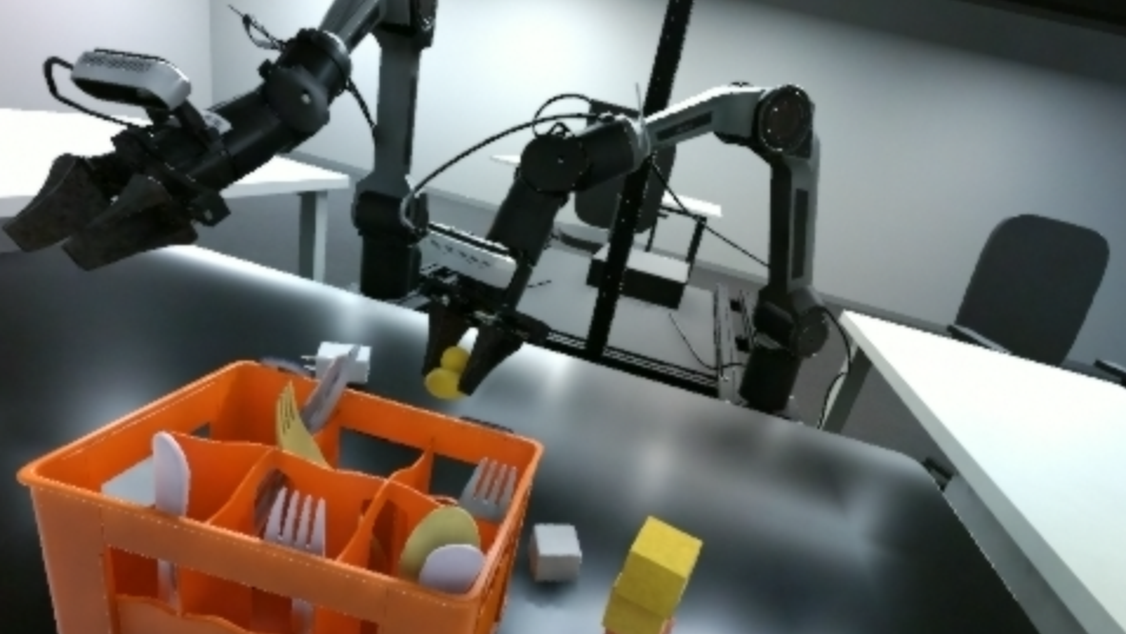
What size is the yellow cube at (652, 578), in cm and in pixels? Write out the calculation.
Actual span: about 4.7 cm
Edges: (639, 605), (677, 530)
Apparent span = sqrt((677 - 639)^2 + (605 - 530)^2) = 84 px
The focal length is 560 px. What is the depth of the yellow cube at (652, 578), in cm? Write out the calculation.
Depth = focal length * actual span / apparent span = 560 * 4.7 / 84 = 31.3 cm
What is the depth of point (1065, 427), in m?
0.982
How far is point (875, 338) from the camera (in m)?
1.273
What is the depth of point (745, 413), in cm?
77.6
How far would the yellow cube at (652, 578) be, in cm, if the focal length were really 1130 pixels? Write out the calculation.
Depth = focal length * actual span / apparent span = 1130 * 4.7 / 84 = 63.2 cm
